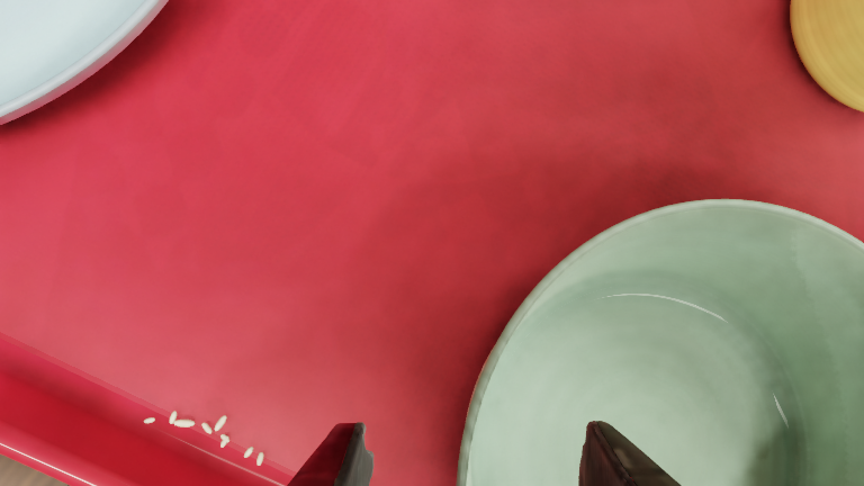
Depth-wise, along the approach, the spot at <856, 369> lies in front of the fingers by 5.1 cm.
Relative to the end effector, the spot at <856, 369> falls on the right.
For the TCP to aim directly at the spot at <449, 65>, the required in-plane correction is 0.2 cm left and 4.3 cm up.
The distance from the fingertips to the spot at <69, 441> is 9.6 cm.
Only counting the approach direction, the spot at <449, 65> is forward of the fingertip plane by 10.5 cm.
